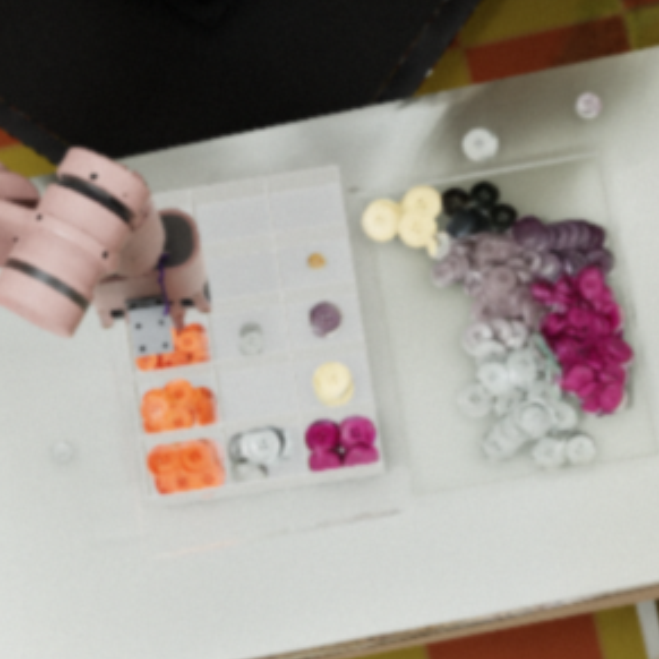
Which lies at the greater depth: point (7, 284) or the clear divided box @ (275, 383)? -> clear divided box @ (275, 383)
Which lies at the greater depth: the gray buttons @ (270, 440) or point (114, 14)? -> point (114, 14)
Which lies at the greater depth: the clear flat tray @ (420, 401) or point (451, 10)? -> point (451, 10)
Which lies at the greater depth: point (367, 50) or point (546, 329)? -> point (367, 50)
